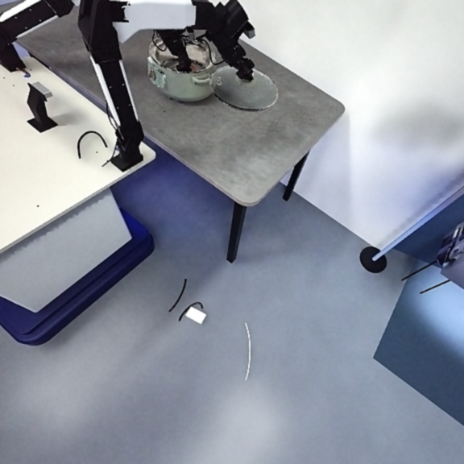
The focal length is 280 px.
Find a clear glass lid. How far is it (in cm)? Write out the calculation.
Position in the image: (263, 93)
Edges: (209, 85), (277, 93)
Size in the image = sqrt((277 - 209)**2 + (93 - 85)**2) = 68 px
Physical size ~ 23.2 cm
Depth = focal length * physical size / size in the image = 280 * 23.2 / 68 = 95.5 cm
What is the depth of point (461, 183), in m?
1.280
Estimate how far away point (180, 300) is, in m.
1.492
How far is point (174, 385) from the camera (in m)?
1.309
